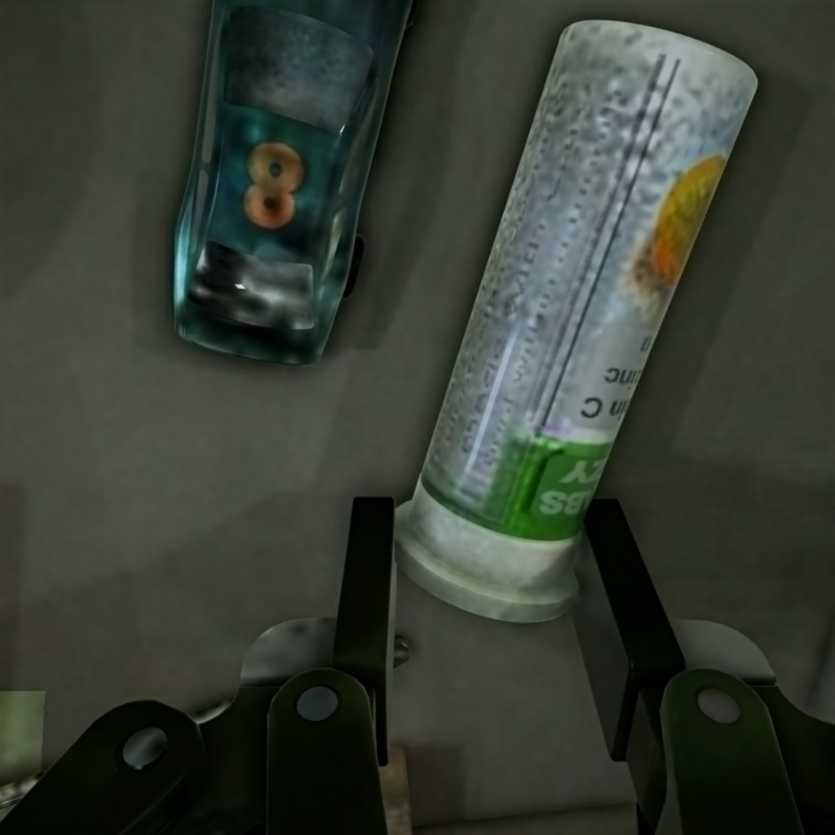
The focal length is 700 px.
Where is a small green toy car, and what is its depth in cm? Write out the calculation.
Pixel: (280, 204)
Edges: (193, 157), (365, 185)
Size in the image = √((365 - 193)² + (185 - 157)²) = 174 px
Actual size ≈ 2.5 cm
Depth = focal length × actual size / size in the image = 700 × 2.5 / 174 = 10.1 cm
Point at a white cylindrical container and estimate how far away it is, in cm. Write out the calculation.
Pixel: (614, 207)
Edges: (474, 523), (670, 31)
Size in the image = √((670 - 474)² + (523 - 31)²) = 530 px
Actual size ≈ 7.1 cm
Depth = focal length × actual size / size in the image = 700 × 7.1 / 530 = 9.4 cm
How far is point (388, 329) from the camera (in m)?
0.125
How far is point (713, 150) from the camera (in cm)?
9.3
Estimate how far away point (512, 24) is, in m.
0.109
